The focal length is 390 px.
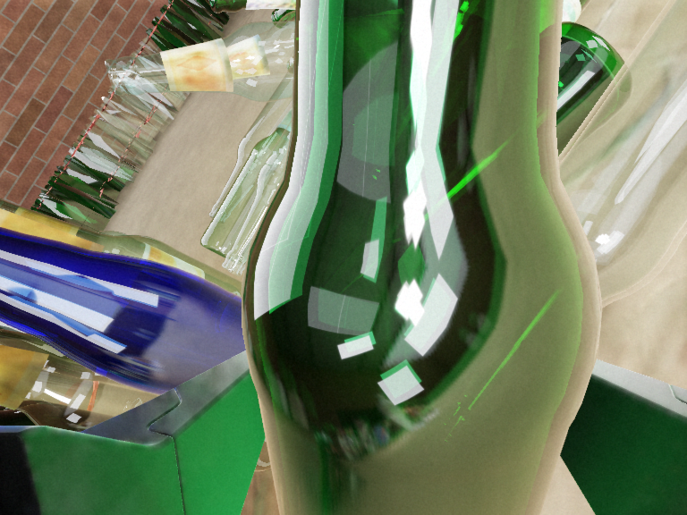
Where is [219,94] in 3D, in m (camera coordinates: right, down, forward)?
(-0.394, -0.520, 1.238)

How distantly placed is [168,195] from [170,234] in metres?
0.26

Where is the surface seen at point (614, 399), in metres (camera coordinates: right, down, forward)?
(0.049, 0.026, 0.071)

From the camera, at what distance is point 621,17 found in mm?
270

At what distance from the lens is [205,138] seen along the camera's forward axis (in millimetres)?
1082

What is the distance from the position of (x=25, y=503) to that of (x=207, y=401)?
3.3cm

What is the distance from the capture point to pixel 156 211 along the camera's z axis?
1090 millimetres

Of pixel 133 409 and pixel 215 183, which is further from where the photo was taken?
pixel 215 183

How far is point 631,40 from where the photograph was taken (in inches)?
10.05

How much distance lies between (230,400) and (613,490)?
2.88 inches

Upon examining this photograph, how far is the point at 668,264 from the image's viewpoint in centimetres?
18.5

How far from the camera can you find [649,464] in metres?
0.06

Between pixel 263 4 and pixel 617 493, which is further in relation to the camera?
pixel 263 4

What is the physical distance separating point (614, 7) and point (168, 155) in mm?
1408

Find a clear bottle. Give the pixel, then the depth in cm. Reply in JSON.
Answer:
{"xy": [238, 67], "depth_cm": 32.0}

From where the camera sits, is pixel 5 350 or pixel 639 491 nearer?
pixel 639 491

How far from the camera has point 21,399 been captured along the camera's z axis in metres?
0.21

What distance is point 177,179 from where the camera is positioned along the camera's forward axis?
109.3 centimetres
